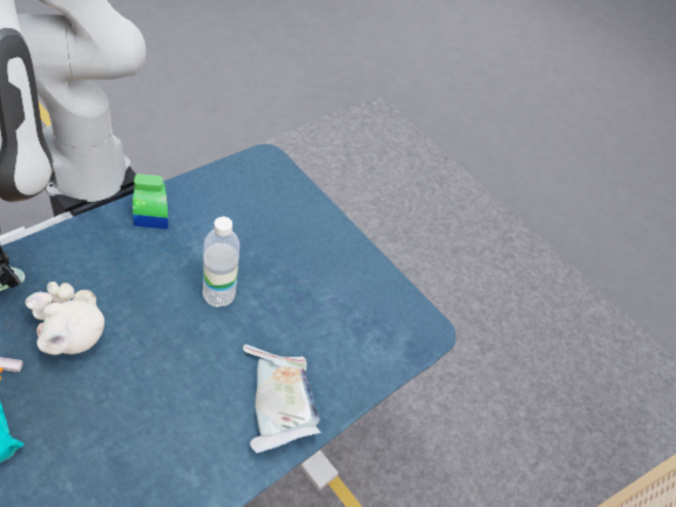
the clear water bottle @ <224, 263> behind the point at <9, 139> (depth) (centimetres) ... 23.3
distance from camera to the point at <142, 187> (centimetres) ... 136.2
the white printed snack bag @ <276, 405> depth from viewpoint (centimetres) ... 117.3
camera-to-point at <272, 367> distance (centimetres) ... 123.0
